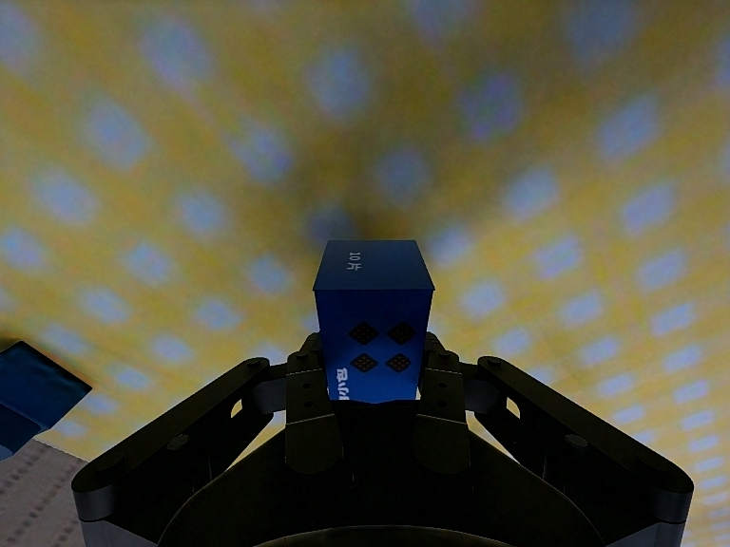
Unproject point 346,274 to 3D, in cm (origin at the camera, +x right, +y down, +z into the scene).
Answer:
(-0.8, 0.1, 10.7)

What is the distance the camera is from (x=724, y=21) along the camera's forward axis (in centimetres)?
12.5

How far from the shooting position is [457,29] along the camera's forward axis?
0.124 metres

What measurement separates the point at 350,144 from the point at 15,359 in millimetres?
300

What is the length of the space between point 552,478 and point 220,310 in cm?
20.6

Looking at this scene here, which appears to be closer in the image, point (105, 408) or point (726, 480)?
point (105, 408)

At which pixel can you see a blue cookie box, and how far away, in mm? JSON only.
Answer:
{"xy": [367, 292], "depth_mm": 98}

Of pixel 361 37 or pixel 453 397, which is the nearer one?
pixel 453 397

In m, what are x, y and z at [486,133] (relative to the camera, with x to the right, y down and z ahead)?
(0.067, -0.078, 0.145)

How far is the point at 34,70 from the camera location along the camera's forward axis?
0.129 m

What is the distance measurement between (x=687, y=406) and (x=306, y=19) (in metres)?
0.456

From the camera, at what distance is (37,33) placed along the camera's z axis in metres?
0.122

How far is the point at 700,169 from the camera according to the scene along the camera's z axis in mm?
156

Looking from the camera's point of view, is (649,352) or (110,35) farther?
(649,352)

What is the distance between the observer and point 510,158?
15.1 centimetres

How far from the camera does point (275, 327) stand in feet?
0.676

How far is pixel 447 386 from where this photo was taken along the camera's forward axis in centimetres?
8.0

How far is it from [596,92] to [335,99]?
13.7 centimetres
